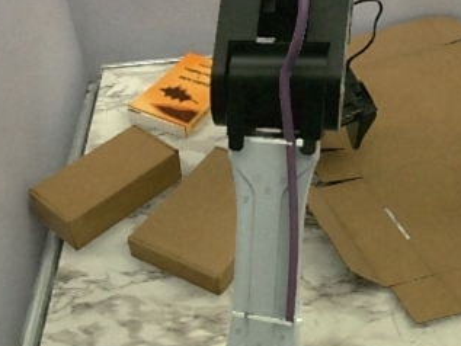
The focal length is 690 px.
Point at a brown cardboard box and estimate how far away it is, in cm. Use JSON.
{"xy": [108, 198], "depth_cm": 87.3}
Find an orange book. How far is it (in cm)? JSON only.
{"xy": [176, 105], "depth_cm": 105.1}
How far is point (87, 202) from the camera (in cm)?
86.8
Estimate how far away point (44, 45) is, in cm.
102.3
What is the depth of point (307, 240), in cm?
84.3
